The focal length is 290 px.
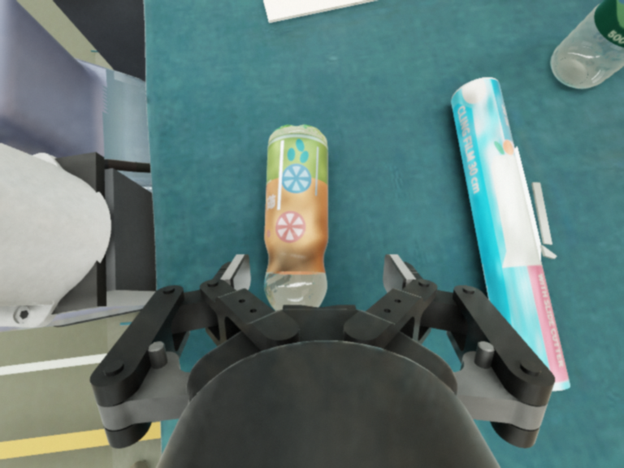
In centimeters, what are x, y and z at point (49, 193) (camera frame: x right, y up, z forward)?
(-23.3, 3.6, 25.5)

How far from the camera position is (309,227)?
251mm

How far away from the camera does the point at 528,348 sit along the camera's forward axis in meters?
0.095

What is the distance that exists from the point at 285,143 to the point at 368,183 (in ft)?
0.354

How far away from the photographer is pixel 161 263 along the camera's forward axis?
0.305 m

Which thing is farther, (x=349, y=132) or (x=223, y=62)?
(x=223, y=62)

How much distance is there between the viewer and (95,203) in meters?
0.300

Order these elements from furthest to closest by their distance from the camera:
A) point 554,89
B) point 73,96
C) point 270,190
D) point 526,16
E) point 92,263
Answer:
1. point 73,96
2. point 526,16
3. point 554,89
4. point 92,263
5. point 270,190

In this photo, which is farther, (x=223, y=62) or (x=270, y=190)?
(x=223, y=62)

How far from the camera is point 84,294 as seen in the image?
28.8cm

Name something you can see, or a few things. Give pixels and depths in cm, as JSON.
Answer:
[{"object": "plastic wrap roll", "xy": [523, 272], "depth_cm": 25.2}, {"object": "bottle", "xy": [302, 279], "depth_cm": 24.3}]

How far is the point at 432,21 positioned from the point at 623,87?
0.788 ft

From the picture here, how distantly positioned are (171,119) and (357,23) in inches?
10.38

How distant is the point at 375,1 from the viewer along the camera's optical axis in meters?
0.376

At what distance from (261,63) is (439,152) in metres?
0.241

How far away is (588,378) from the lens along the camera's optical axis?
277 millimetres

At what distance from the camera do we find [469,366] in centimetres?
9.8

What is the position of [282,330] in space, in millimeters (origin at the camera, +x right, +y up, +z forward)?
(-10, -31, 92)
